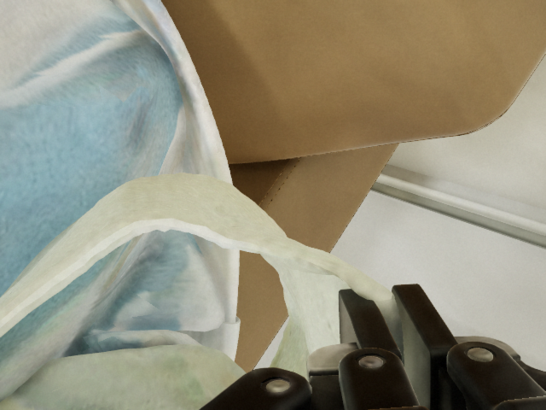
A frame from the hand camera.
Q: the depth at the white fabric basket near 213,158, in m?
A: about 0.357 m
Q: Give me the side offset to the white fabric basket near 213,158, measured from the fingertips. In m, please.
A: left: 0.050 m
